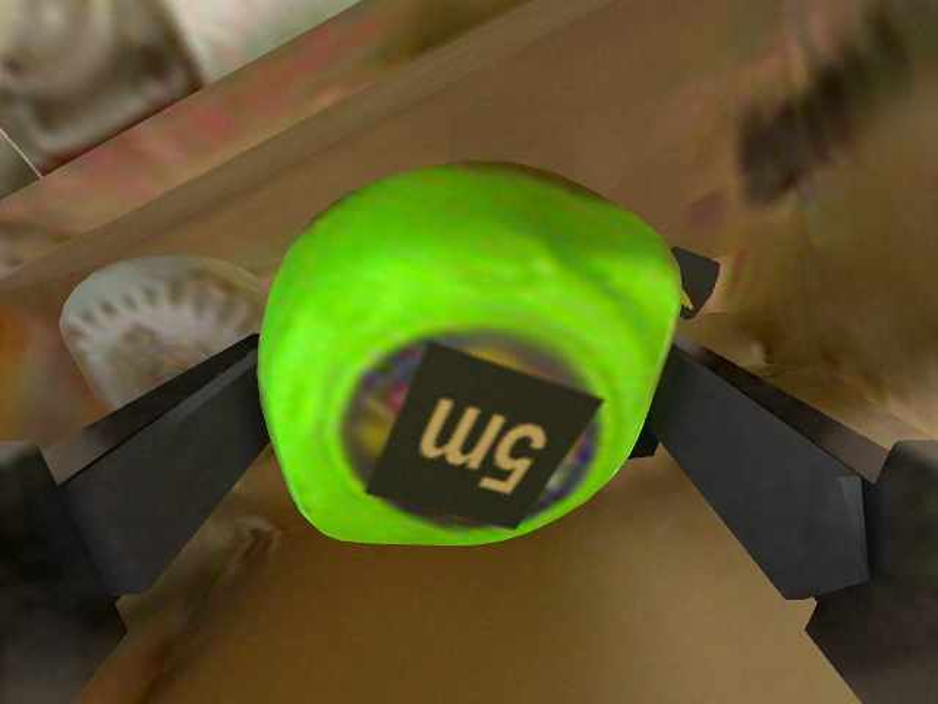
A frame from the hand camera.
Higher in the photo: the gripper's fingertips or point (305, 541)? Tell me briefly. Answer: The gripper's fingertips are higher in the photo.
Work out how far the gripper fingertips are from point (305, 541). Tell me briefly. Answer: About 7.0 cm.
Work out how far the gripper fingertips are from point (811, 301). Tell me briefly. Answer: About 7.7 cm.
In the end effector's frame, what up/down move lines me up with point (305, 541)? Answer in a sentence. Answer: Go 5.4 cm down.
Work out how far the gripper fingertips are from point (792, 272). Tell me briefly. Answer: About 7.4 cm.
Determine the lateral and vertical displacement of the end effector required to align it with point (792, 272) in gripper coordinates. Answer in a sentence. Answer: You'd move 7.0 cm right and 1.7 cm up.
